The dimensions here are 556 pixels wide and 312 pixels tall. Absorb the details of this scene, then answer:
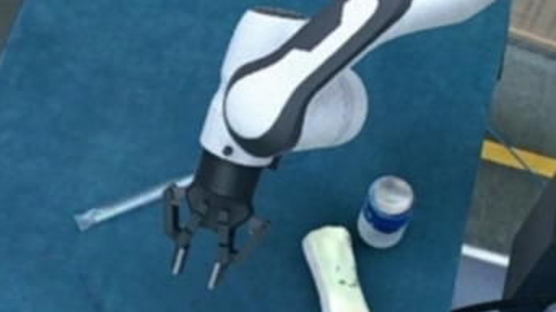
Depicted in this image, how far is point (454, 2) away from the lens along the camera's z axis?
1.17 metres

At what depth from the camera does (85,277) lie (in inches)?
63.41

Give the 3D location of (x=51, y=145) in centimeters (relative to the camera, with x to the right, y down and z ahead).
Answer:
(-31.7, -1.5, 168.9)

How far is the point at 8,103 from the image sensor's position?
1713 millimetres

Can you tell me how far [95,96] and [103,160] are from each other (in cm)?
10.1

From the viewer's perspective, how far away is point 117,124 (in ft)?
5.61

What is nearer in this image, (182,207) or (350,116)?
(350,116)

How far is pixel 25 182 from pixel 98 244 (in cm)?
13.8

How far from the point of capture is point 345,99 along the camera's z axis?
1288mm

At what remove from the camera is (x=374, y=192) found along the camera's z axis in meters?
1.56

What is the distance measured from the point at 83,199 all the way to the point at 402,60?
510mm

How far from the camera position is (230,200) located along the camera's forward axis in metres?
1.41

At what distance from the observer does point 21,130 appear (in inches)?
66.77

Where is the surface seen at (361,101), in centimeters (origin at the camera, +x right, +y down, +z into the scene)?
(9.2, -6.0, 131.2)

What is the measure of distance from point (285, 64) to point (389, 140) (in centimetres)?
54.1
